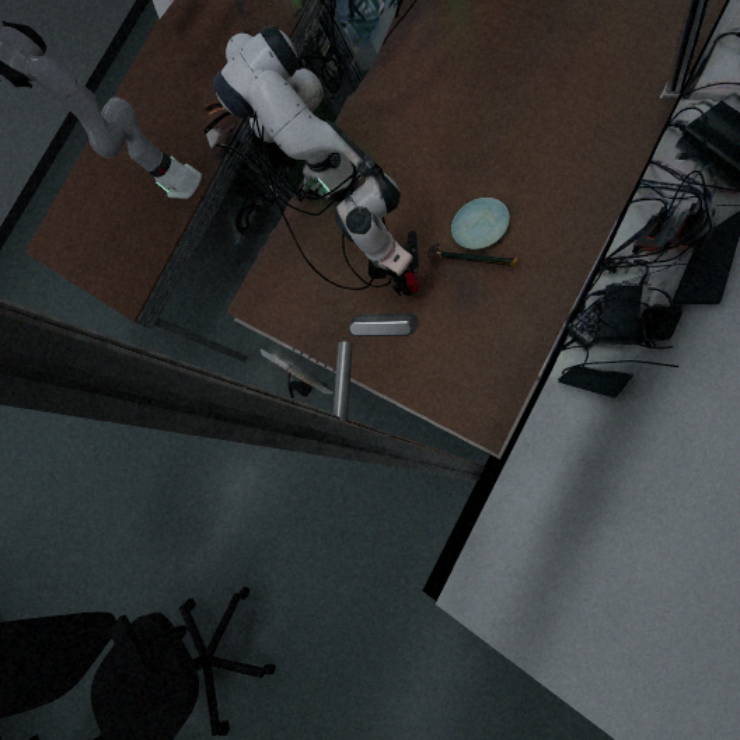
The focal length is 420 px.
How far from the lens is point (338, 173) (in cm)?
154.1

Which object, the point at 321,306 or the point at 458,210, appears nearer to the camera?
the point at 458,210

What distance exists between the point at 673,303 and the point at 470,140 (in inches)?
33.86

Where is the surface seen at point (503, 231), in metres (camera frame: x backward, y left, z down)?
(-1.276, -0.418, -0.429)

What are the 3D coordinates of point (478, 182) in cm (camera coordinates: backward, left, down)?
(-137.8, -36.5, -62.5)

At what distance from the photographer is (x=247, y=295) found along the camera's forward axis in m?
1.70

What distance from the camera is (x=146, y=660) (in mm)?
1511

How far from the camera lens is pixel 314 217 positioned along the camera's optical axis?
1655 mm

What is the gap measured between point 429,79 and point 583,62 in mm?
548

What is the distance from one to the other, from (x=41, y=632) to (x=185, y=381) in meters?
1.88

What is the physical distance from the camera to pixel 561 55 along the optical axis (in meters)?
1.37

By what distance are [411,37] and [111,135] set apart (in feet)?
4.23

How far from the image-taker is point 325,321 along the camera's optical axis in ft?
4.90

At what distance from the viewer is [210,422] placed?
0.969 feet

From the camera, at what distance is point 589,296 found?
44.40 inches

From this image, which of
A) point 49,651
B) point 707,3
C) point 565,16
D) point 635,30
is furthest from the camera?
point 49,651

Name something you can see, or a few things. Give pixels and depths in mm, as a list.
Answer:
- flat black panel (718, 259): 1006 mm
- plate (478, 229): 1330 mm

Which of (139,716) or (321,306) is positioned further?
(139,716)
